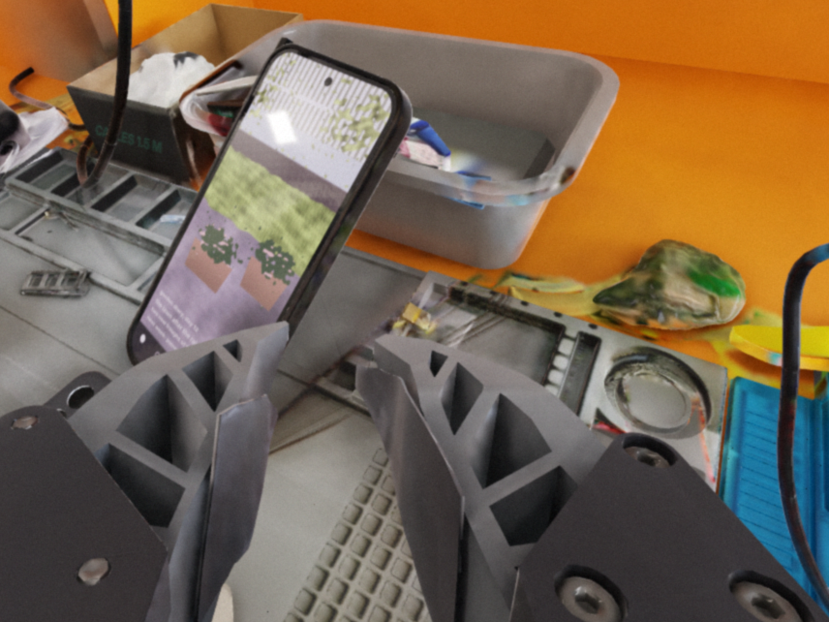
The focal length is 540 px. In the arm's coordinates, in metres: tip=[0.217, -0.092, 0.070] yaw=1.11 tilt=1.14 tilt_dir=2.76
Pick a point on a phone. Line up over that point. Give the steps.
Phone: pixel (295, 139)
Spot straight below the gripper: (362, 526)
Gap right in the image ≈ -0.018 m
Gap up in the image ≈ 0.117 m
Image right, in the arm's axes = (cos(yaw), sin(yaw)) = (cos(1.11), sin(1.11)) = (0.445, 0.896)
Image up, in the arm's axes = (-sin(yaw), cos(yaw)) = (-0.896, 0.445)
Move = gap right * image right + gap up * image up = -0.018 * (0.445, 0.896) + 0.117 * (-0.896, 0.445) = (-0.113, 0.036) m
Goal = tip + move = (0.217, -0.092) + (-0.113, 0.036) = (0.104, -0.056) m
Length of the move = sqrt((-0.113)^2 + 0.036^2) = 0.119 m
Lined up already (within 0.02 m)? 0.119 >= 0.02, so no
